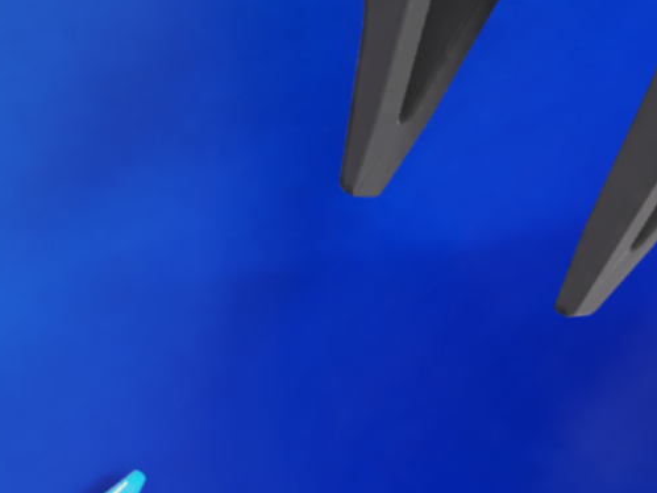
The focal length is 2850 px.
Relative to the camera, point [61, 317] sits at a depth of 0.59 m.
Measured from the camera, point [232, 204] is 0.62 m away.
The range from the camera to point [198, 16] is 0.65 m.
Point [346, 355] appears at a camera distance of 0.59 m.
Point [390, 388] sits 0.59 m from the camera.
